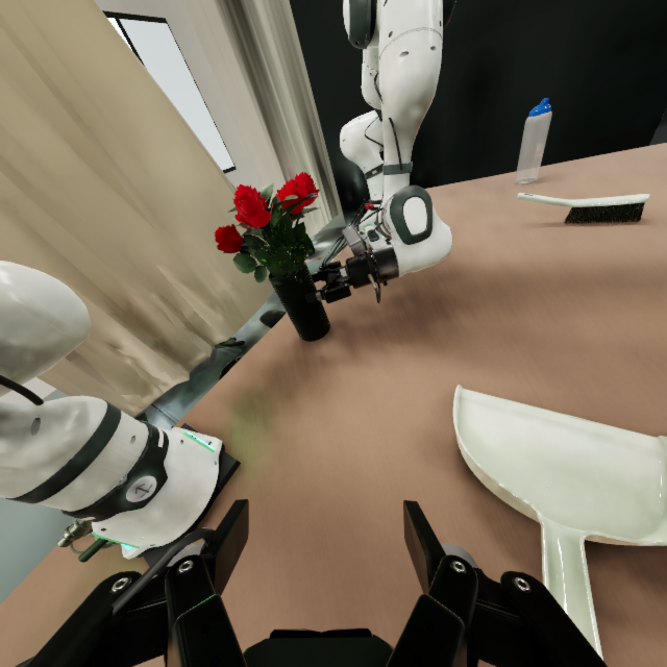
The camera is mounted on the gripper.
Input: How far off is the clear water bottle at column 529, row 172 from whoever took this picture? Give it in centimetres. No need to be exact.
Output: about 95 centimetres
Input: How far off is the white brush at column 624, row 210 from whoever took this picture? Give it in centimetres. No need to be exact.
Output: about 60 centimetres
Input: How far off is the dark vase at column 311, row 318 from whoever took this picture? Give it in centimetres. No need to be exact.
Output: about 58 centimetres
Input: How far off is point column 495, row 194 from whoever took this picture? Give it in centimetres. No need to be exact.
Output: about 101 centimetres
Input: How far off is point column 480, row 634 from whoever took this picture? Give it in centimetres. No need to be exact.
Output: about 7 centimetres
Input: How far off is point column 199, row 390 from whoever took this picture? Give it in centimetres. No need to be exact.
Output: about 177 centimetres
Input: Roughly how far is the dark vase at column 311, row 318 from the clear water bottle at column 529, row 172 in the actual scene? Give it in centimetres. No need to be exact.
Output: about 114 centimetres
